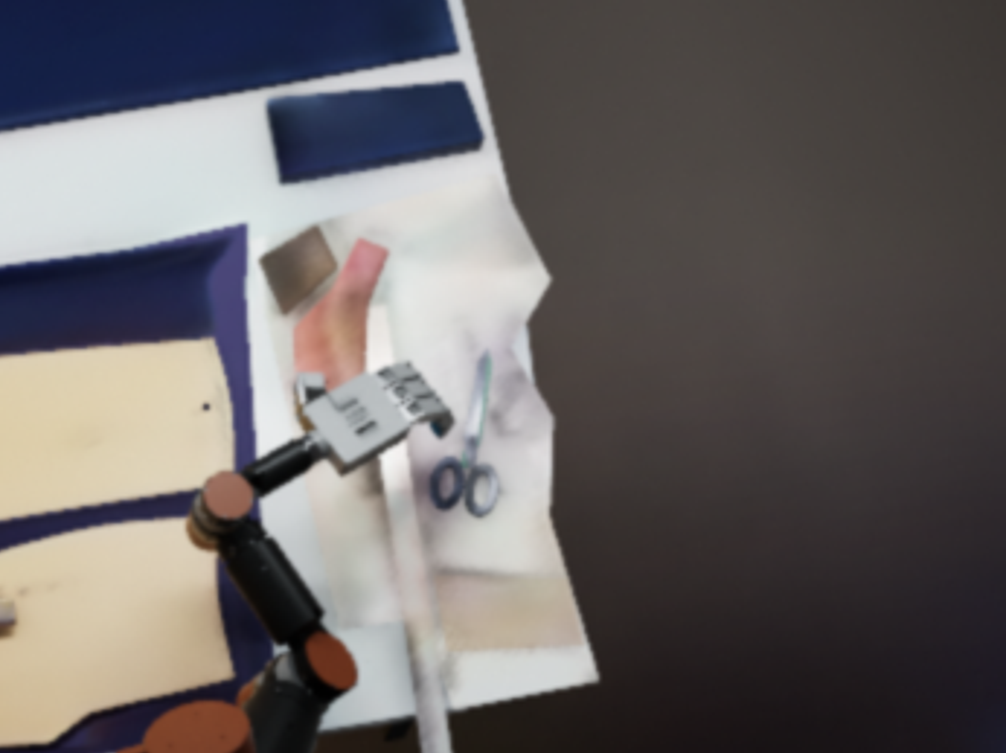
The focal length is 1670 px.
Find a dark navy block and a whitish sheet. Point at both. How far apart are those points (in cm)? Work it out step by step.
Dark navy block: pixel (425, 123), depth: about 260.1 cm
Whitish sheet: pixel (472, 263), depth: about 255.7 cm
Offset in the image plane: about 23.3 cm
Depth offset = 260.1 - 255.7 = 4.4 cm
Straight-line distance = sqrt(offset in the image plane^2 + depth offset^2) = sqrt(23.3^2 + 4.4^2) = 23.7 cm
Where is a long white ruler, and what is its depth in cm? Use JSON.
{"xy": [405, 556], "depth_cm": 238.4}
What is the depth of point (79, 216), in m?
2.551
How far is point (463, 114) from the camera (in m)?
2.610
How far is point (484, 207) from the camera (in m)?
2.592
